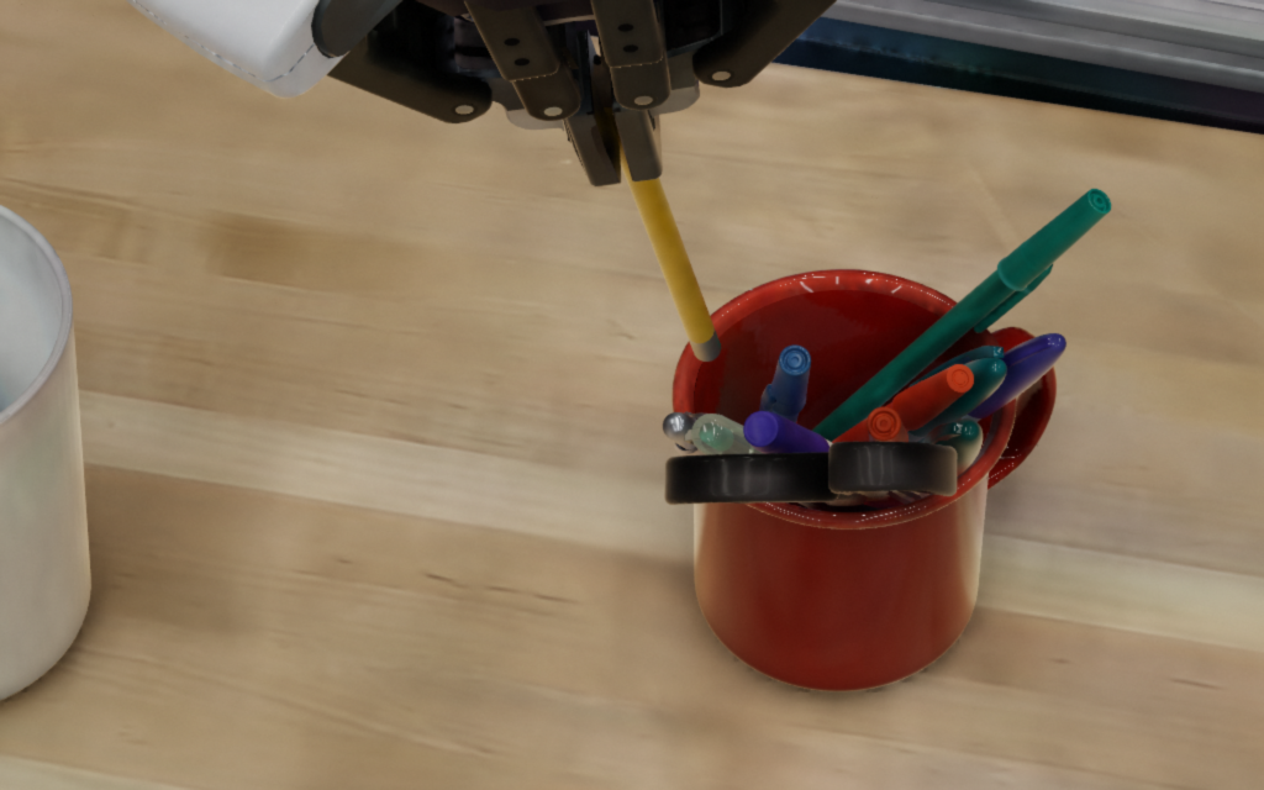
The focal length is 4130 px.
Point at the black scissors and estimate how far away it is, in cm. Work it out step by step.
Pixel: (862, 462)
Endpoints: (665, 470), (956, 477)
Span in pixels = sqrt((956 - 665)**2 + (477 - 470)**2) = 291 px
True span ~ 7.0 cm
Depth = focal length * true span / span in pixels = 4130 * 7.0 / 291 = 99.3 cm
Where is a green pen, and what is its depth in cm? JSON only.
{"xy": [844, 419], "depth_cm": 113.6}
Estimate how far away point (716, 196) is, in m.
1.256
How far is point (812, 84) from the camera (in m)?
1.288
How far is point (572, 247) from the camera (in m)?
1.242
